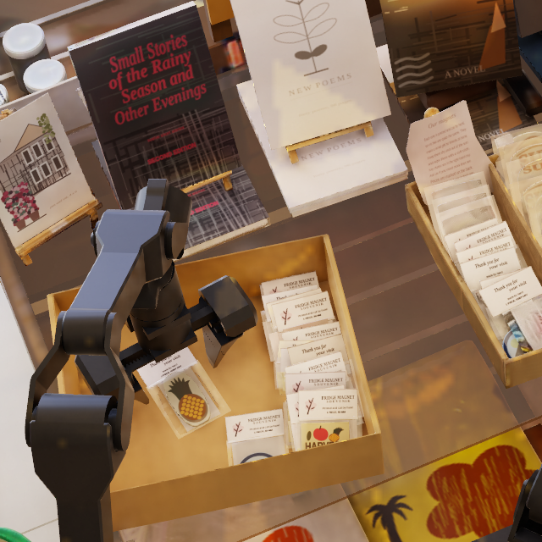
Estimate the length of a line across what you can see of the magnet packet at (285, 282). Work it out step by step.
Physical span ≈ 6.2 cm
Opposite edges: (261, 286), (317, 279)
Span in pixels = √((317 - 261)² + (286 - 279)²) = 56 px
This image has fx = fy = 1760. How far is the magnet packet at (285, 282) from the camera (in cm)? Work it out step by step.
Depth = focal length · physical span / span in pixels = 1760 · 6.2 / 56 = 194.9 cm
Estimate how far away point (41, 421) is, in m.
1.462
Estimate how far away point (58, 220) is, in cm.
200.7
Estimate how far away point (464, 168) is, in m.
1.959
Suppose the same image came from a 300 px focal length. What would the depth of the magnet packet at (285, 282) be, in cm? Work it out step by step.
Depth = focal length · physical span / span in pixels = 300 · 6.2 / 56 = 33.2 cm
